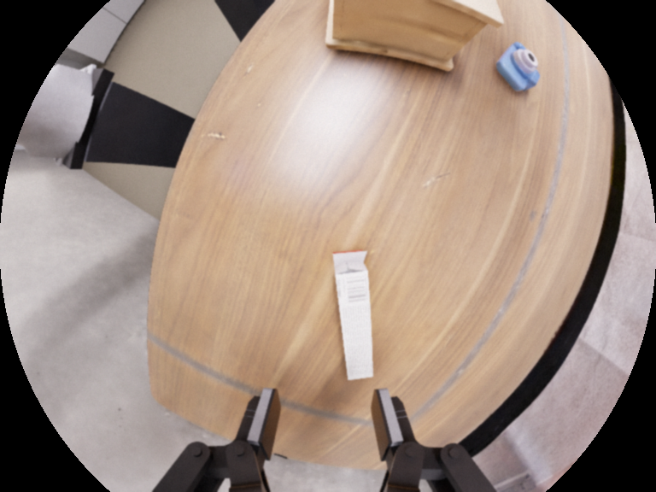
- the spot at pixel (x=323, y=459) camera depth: 0.35 meters
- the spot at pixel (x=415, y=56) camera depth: 0.17 meters
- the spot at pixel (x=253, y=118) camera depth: 0.20 meters
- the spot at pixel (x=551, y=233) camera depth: 0.23 meters
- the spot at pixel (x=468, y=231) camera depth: 0.23 meters
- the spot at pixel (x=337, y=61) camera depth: 0.19 meters
